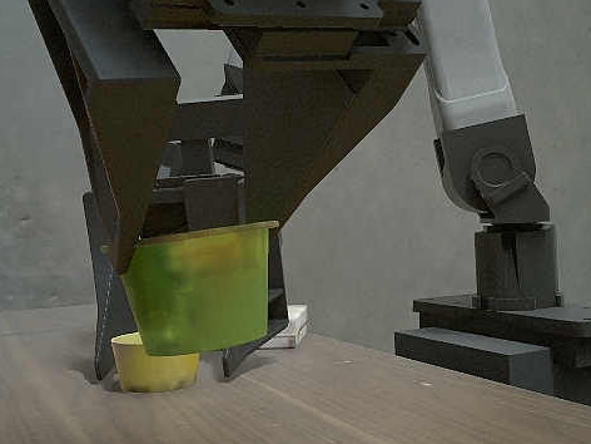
Is point 140,242 further back in the scene than point 413,198?
No.
whats closer to the camera point 54,414 or the green cup located at 188,294
Tell me briefly.
Going with the green cup located at 188,294.
is point 50,356 further away than 800 mm from cam
No.
is point 180,111 closer than 250 mm to the camera
No.
How distant is the green cup located at 188,294 from point 281,85? Tell me briefly.
About 71 mm.
Depth-wise, point 14,143 or point 281,85: which comes first? Tell me briefly.
point 281,85
I want to know how far point 180,111 is from point 14,143. Answer in a sentence.
I get 496 mm.
